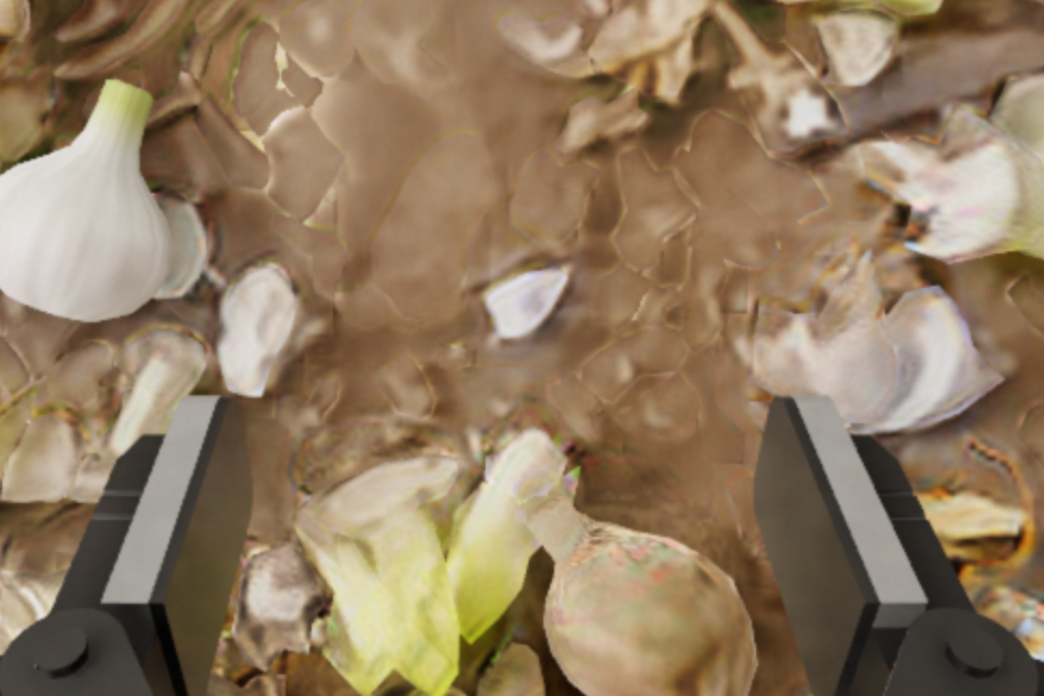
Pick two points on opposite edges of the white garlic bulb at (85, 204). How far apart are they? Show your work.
Actual size ≈ 4.2 cm
Opposite edges: (43, 156), (159, 287)
Apparent size = √((159 − 43)² + (287 − 156)²) = 175 px
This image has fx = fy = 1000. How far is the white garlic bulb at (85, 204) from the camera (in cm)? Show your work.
Distance = focal length × actual size ÷ apparent size = 1000 × 4.2 ÷ 175 = 24.0 cm
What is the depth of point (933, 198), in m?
0.25
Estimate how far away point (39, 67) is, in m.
0.27
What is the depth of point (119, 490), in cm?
12.4
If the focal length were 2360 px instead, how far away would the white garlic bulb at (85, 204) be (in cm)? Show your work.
Distance = focal length × actual size ÷ apparent size = 2360 × 4.2 ÷ 175 = 56.6 cm
